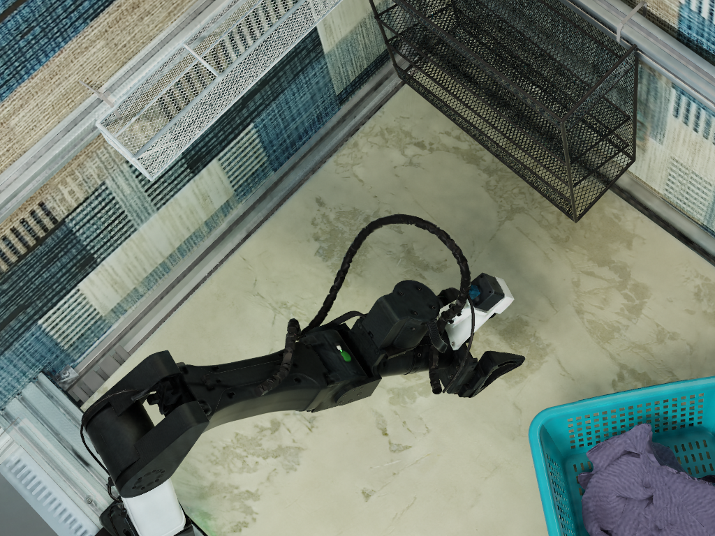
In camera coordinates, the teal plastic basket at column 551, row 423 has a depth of 5.2 feet.
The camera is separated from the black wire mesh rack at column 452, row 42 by 5.0 feet.
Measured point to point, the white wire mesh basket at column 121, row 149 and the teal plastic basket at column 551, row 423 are 2.0 feet apart.
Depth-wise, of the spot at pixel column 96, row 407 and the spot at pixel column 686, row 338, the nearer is the spot at pixel column 96, row 407.
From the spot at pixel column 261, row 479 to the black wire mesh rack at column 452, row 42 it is 2.0 feet.
